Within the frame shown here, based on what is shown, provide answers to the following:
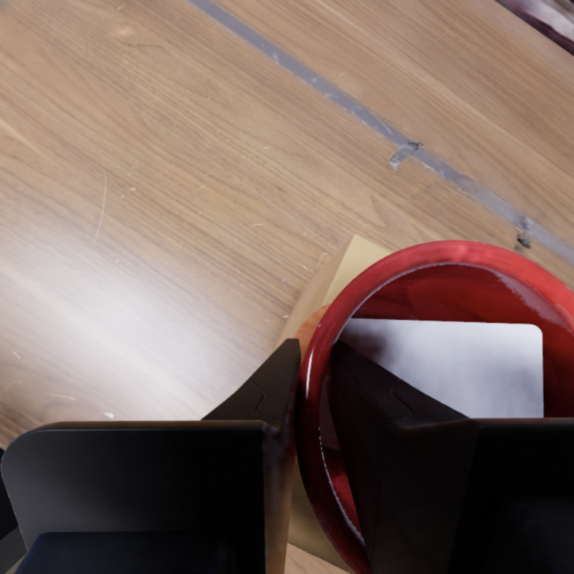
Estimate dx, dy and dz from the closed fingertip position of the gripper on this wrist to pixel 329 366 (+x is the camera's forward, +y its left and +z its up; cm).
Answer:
(-1.3, -0.5, -0.1)

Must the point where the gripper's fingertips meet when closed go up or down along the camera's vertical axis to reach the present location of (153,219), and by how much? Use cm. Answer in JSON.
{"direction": "up", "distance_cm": 8.8}

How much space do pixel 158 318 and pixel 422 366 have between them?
10.02 inches

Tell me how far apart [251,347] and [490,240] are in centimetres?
29.0

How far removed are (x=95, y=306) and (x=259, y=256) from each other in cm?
15.7

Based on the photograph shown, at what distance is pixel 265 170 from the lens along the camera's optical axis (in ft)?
1.176

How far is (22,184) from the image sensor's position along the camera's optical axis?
320 millimetres

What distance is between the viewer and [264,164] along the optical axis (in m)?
0.360

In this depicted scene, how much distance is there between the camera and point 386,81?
0.403 meters

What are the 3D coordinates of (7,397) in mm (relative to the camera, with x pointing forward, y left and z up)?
(285, 235, -92)

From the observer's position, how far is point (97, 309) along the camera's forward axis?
1.011ft

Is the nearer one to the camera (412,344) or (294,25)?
(412,344)

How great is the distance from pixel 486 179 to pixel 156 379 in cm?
41.7

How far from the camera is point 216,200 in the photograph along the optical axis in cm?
34.4

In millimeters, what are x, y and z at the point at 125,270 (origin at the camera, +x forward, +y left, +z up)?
(318, 151, 15)

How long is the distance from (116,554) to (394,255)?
0.079 metres

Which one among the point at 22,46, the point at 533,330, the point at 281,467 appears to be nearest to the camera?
the point at 281,467

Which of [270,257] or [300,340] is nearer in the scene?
[300,340]

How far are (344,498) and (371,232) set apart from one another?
0.959ft

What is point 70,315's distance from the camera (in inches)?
11.97

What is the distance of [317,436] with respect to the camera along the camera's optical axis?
79mm

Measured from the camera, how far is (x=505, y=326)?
0.353 ft

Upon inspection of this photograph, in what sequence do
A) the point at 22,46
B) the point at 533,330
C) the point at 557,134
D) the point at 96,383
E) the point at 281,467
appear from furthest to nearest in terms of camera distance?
the point at 557,134
the point at 22,46
the point at 96,383
the point at 533,330
the point at 281,467

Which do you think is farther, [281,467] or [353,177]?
[353,177]

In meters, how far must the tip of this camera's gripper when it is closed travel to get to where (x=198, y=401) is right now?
0.226

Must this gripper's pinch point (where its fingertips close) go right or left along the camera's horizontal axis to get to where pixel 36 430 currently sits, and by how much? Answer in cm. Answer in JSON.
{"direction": "left", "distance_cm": 3.3}

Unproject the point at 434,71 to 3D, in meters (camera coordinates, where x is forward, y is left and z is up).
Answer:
(0.416, -0.181, 0.264)
